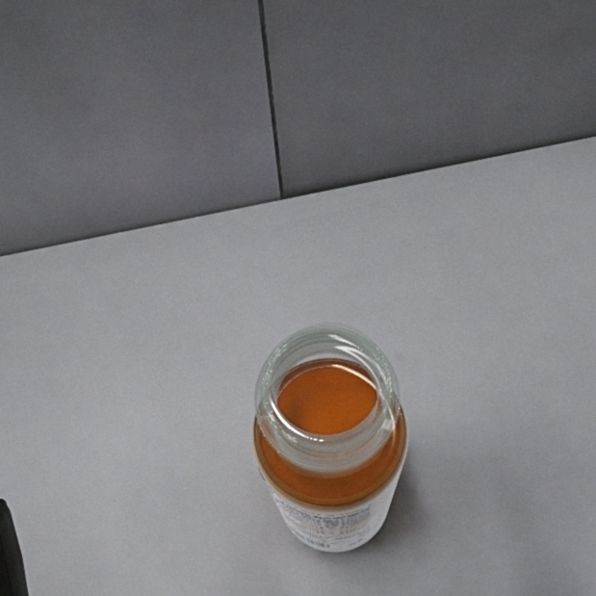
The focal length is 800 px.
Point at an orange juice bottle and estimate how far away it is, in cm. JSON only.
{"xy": [346, 465], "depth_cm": 22.0}
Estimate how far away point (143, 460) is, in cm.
39.8
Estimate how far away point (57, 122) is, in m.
0.35
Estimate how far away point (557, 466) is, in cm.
39.1
